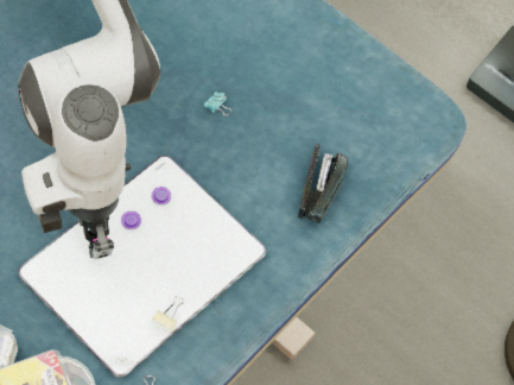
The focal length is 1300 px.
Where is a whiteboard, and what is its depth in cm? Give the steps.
Position in the image: (137, 285)
Edges: (66, 326), (214, 199)
Size in the image = √((214 − 66)² + (326 − 199)²) = 195 px
Real size ≈ 29.7 cm
Depth = focal length × real size / size in the image = 1300 × 29.7 / 195 = 198.0 cm
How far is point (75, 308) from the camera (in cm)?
185.7
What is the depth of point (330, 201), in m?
1.94
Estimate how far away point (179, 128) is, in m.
2.01
